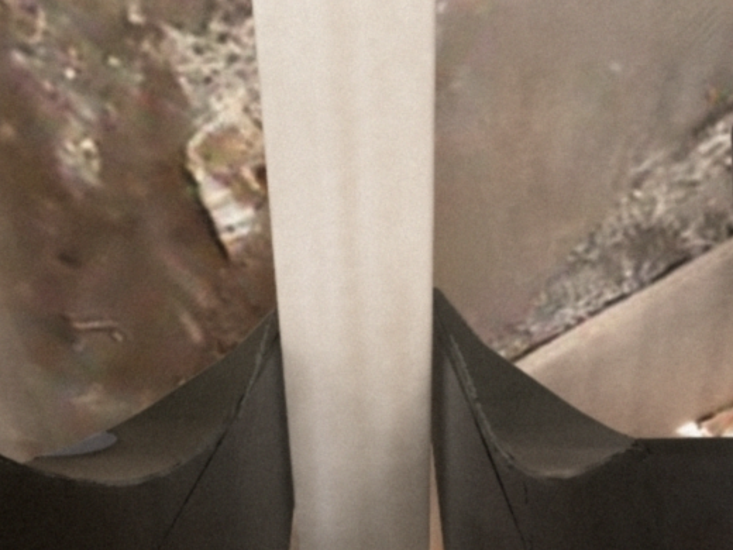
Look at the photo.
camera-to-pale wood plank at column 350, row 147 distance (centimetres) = 10.1
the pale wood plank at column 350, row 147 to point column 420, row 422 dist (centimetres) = 4.7
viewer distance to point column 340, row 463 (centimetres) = 12.2
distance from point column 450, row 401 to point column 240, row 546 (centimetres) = 3.5
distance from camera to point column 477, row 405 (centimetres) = 8.7
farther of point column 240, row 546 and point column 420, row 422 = point column 420, row 422
